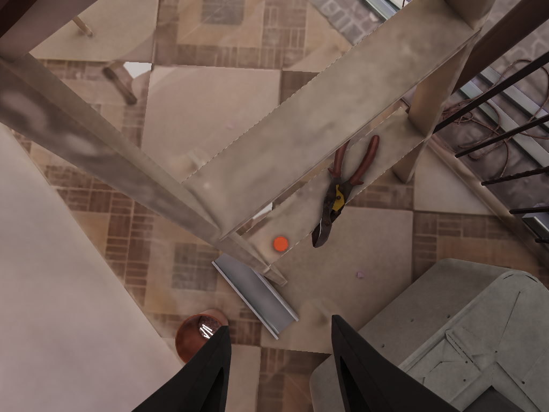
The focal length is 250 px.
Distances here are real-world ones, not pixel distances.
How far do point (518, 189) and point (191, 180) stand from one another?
90.0 centimetres

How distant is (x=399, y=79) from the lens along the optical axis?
297 mm

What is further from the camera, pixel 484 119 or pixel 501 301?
pixel 484 119

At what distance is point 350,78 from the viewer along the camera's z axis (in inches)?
11.78

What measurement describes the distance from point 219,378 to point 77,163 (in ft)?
0.423

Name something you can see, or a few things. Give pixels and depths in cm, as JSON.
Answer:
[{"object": "tin snips", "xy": [338, 193], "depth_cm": 48.4}, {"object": "step ladder", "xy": [387, 62], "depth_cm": 30.0}]

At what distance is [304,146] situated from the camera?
0.964ft

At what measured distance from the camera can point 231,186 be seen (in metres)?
0.292

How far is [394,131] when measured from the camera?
1.677 feet

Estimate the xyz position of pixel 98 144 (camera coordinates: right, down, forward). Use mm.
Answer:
(-94, -33, 135)

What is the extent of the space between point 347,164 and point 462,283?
1.093 ft

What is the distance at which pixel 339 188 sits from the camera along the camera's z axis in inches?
18.99

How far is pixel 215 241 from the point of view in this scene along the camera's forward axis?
0.949ft

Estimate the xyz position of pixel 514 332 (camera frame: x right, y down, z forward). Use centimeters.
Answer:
(42.3, 22.2, 44.4)

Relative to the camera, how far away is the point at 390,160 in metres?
0.506

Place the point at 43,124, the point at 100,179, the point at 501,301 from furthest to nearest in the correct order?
the point at 501,301
the point at 100,179
the point at 43,124

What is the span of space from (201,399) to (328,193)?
1.454ft

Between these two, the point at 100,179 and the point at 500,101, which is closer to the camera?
the point at 100,179
